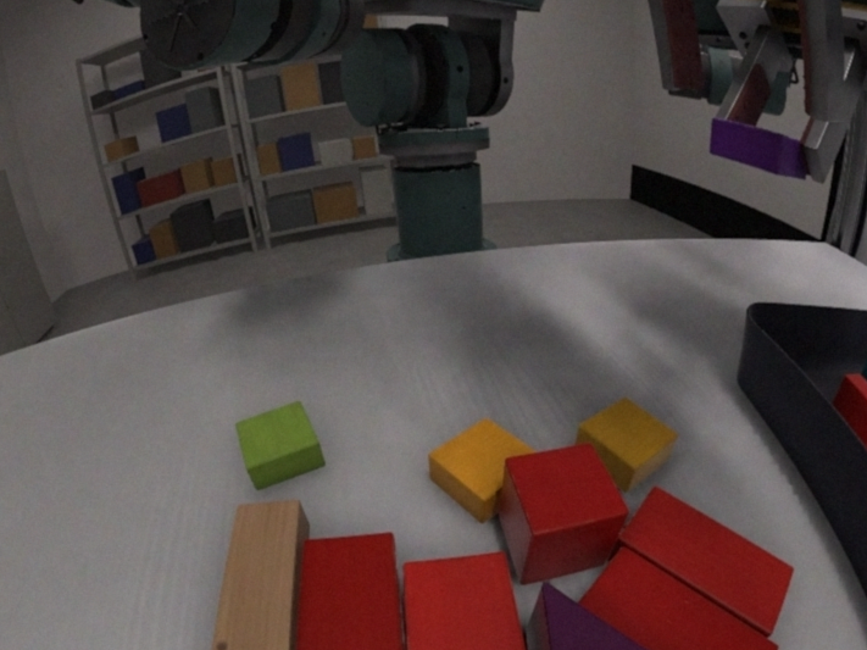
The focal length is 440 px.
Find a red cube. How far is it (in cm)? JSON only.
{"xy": [551, 517], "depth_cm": 10.7}
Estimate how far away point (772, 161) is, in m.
0.087
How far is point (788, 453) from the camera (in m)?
0.137
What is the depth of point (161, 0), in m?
0.117
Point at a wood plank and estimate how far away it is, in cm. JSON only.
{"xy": [251, 648], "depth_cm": 9.8}
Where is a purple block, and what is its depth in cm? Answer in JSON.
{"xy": [781, 153], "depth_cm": 8.4}
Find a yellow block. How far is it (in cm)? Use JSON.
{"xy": [467, 456], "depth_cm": 14.9}
